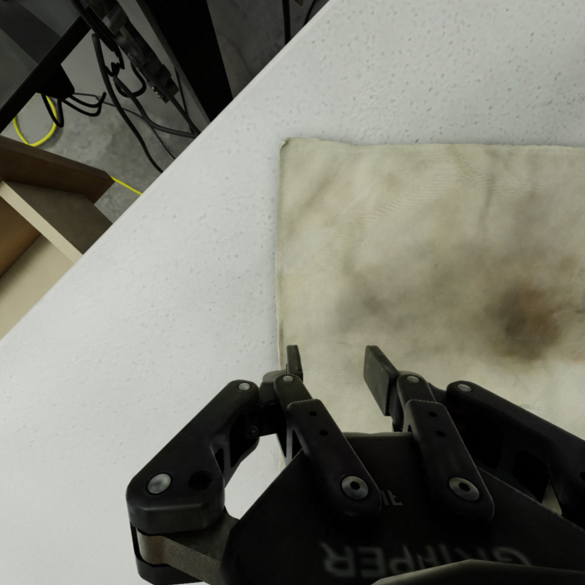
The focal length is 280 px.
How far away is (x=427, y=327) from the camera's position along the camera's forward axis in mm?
226

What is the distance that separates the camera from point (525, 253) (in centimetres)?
22.1

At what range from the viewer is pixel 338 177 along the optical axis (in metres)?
0.195

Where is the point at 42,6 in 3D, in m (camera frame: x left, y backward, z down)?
(0.192, -0.217, -0.220)

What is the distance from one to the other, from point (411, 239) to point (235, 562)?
0.205 metres

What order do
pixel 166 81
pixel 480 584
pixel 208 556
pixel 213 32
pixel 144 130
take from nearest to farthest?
pixel 480 584, pixel 208 556, pixel 166 81, pixel 213 32, pixel 144 130

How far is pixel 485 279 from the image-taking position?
0.222m

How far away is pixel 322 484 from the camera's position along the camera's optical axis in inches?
2.67

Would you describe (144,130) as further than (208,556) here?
Yes

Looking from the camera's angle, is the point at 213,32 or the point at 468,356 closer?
the point at 468,356

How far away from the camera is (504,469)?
100mm

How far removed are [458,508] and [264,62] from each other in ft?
3.870

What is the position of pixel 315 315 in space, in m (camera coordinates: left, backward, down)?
(-0.018, -0.218, 0.019)

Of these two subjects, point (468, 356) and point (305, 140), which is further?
point (468, 356)

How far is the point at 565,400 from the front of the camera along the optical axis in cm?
25.2

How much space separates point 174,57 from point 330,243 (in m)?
0.506

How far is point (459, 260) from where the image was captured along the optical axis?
218 millimetres

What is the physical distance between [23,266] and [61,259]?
4.9cm

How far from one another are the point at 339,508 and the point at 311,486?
1.2 centimetres

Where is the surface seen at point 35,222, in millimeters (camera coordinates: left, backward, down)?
(230, -244, -62)

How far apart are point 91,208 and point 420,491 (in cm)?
40.7

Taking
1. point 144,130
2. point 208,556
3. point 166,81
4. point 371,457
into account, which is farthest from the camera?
point 144,130

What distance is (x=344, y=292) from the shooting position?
21.3 cm
